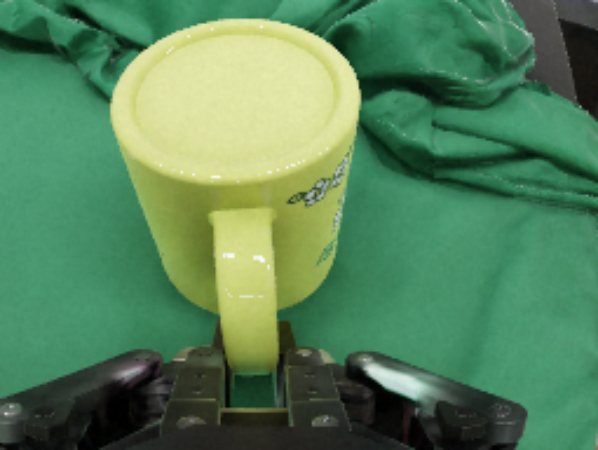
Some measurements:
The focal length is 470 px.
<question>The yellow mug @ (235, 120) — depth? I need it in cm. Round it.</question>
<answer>approximately 14 centimetres</answer>
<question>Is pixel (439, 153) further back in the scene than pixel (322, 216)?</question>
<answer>yes</answer>
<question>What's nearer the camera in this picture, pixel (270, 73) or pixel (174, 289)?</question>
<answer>pixel (270, 73)</answer>
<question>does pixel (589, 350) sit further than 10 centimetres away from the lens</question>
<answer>yes</answer>
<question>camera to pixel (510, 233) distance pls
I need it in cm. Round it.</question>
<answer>approximately 24 centimetres</answer>
